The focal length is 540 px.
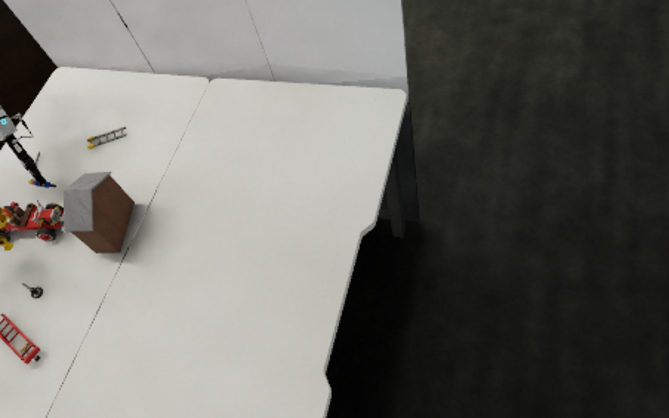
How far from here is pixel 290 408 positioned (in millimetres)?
1082

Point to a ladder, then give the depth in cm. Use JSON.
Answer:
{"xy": [18, 353], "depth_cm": 121.5}

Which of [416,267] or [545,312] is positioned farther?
[416,267]

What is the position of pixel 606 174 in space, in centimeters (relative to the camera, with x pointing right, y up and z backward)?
(99.8, 12.9, -207.1)

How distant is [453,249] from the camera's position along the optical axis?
79.25 inches

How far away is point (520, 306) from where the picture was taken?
1.872m

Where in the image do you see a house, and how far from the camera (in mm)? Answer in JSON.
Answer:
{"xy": [105, 199], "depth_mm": 1287}

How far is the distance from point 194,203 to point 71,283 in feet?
1.189

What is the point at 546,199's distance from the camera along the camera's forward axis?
205.7cm

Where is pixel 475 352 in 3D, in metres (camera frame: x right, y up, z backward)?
(0.459, -0.466, -1.818)

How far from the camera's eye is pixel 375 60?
4.598 ft

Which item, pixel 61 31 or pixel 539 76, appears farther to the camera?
pixel 539 76

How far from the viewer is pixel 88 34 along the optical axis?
1.594 meters

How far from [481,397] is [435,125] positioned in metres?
1.101

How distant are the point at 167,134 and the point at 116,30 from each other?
13.68 inches

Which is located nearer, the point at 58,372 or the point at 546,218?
the point at 58,372

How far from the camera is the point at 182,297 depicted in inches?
49.27

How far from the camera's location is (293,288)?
121.4cm

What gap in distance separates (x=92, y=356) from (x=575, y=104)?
6.533ft

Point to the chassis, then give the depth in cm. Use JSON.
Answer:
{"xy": [51, 218], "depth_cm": 135.4}
